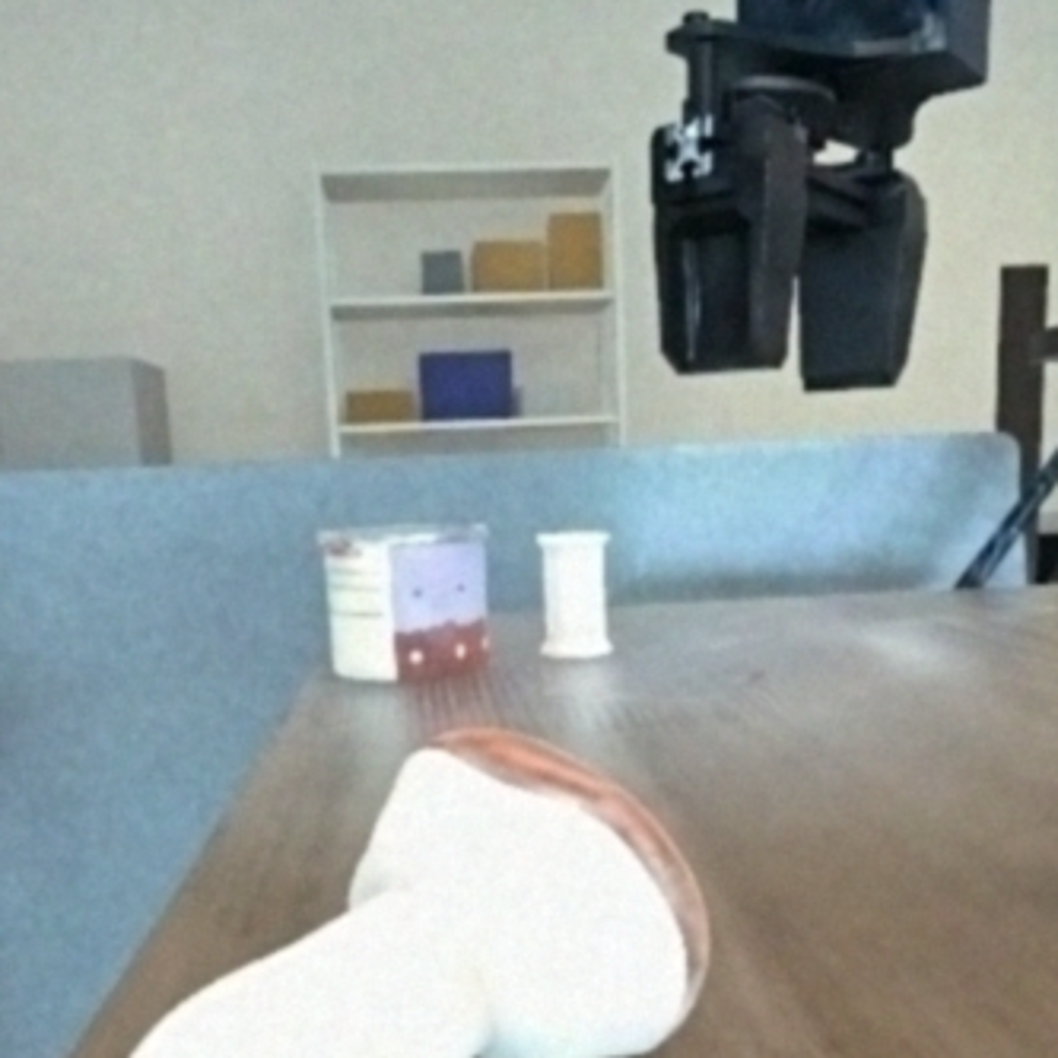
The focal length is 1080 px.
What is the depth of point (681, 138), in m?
0.212
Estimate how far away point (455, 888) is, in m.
0.132
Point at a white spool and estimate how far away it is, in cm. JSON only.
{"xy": [579, 567], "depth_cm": 44.6}
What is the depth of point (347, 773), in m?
0.297
